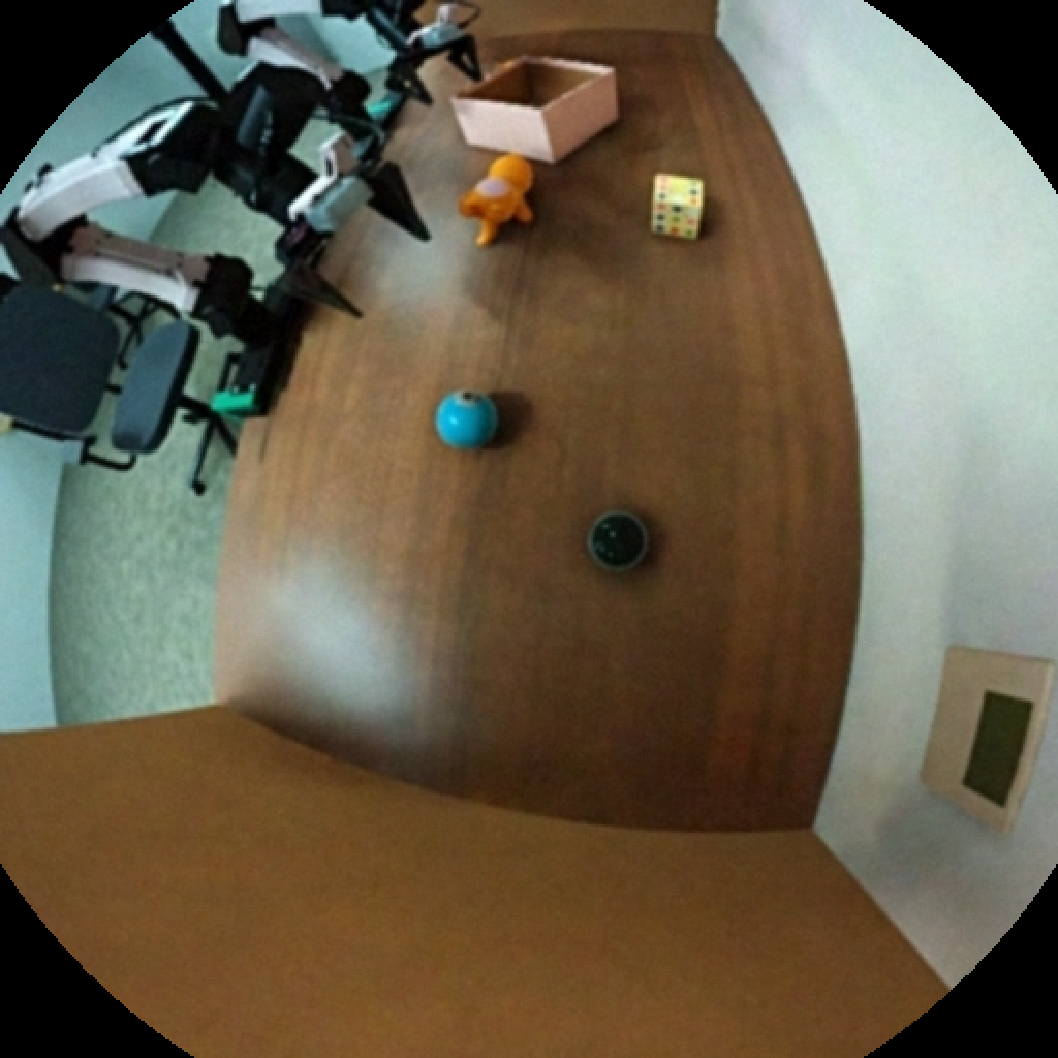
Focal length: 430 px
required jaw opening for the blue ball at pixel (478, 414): 5.7 cm
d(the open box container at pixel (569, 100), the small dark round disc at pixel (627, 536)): 60.6 cm
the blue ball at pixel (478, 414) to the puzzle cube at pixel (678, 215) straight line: 34.5 cm
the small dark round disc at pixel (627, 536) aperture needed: 5.1 cm
